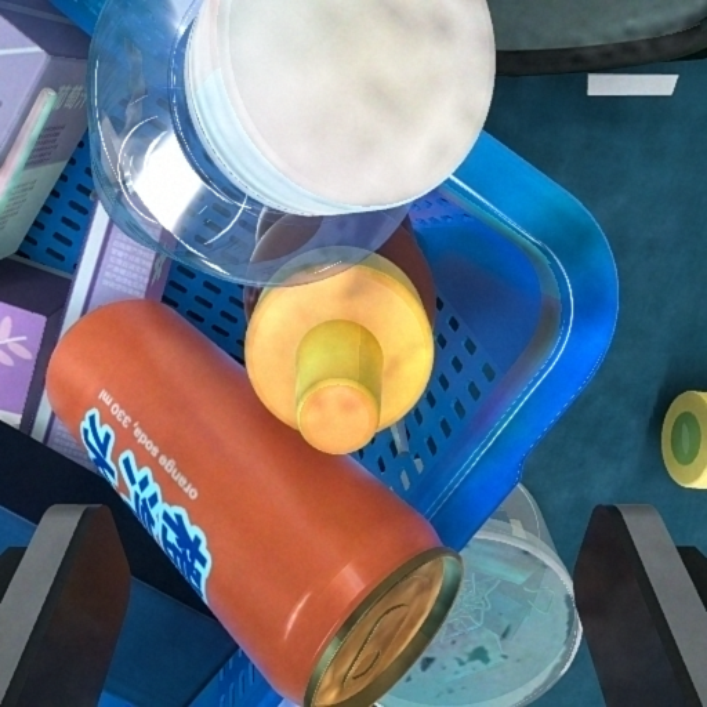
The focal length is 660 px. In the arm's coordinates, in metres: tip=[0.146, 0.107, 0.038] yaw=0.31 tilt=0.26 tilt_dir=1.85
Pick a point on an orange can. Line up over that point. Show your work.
Orange can: at (264, 566)
Going straight down, the gripper lands at: (350, 408)
Offset right in the picture ≈ -0.019 m
Offset up in the picture ≈ -0.041 m
Picture right, in the arm's axes = (cos(yaw), sin(yaw)) = (cos(0.31), sin(0.31)) = (0.952, 0.305)
Picture up, in the arm's axes = (-sin(yaw), cos(yaw)) = (-0.305, 0.952)
Move = offset right · picture right + offset up · picture up = -0.019 · (0.952, 0.305) + (-0.041) · (-0.305, 0.952) = (-0.006, -0.045) m
New position = tip + move = (0.146, 0.107) + (-0.006, -0.045) = (0.140, 0.062) m
Distance to move = √((-0.006)² + (-0.045)²) = 0.045 m
Lined up before the move (within 0.02 m)? 0.045 ≥ 0.02, so no
